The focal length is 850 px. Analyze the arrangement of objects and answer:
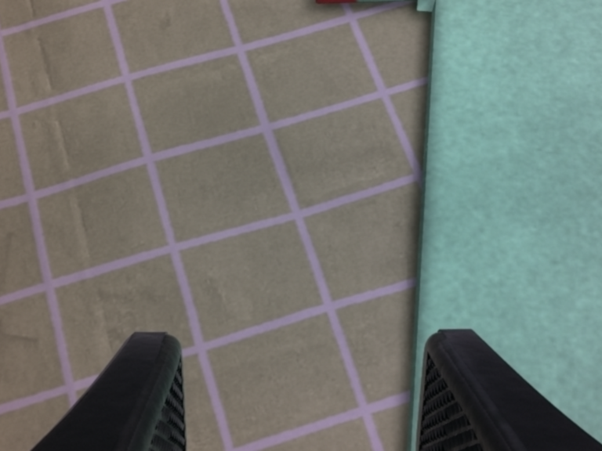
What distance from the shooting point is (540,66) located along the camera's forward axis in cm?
33.5

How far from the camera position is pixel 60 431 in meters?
0.08

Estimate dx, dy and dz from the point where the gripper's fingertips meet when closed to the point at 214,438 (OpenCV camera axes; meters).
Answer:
(-0.030, 0.050, 0.175)

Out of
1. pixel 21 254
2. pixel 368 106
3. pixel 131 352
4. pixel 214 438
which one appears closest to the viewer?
pixel 131 352

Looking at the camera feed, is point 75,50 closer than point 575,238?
No

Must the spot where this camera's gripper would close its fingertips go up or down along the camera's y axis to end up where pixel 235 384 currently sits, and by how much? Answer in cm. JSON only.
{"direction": "down", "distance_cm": 3.4}

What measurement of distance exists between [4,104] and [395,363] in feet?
0.61

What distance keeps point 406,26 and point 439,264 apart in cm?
10.6

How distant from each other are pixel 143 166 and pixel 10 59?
7.7cm

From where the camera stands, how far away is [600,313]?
29.7 cm

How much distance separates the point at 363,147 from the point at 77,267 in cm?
11.6

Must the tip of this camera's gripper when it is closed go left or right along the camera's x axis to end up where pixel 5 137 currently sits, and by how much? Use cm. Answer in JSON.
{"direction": "left", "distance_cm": 11.6}

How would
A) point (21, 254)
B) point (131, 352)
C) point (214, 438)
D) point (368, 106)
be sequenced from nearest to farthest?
point (131, 352) → point (214, 438) → point (21, 254) → point (368, 106)

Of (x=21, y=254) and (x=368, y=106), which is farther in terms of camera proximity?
(x=368, y=106)

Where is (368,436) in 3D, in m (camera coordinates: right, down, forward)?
(0.023, 0.071, 0.287)

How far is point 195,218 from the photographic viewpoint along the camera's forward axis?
12.58 inches

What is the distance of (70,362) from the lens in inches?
11.79

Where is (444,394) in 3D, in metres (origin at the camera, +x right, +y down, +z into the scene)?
(0.017, 0.019, 0.098)

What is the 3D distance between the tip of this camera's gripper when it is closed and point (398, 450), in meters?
0.18

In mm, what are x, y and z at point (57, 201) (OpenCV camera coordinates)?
(-92, -9, 324)

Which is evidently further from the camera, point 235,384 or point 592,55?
point 592,55

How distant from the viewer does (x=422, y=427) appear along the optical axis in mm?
111

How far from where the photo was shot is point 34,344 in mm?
302

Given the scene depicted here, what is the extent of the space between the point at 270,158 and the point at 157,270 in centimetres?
6.1

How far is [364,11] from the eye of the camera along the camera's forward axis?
0.35 metres

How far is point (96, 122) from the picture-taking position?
33.7 cm

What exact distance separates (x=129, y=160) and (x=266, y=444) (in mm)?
121
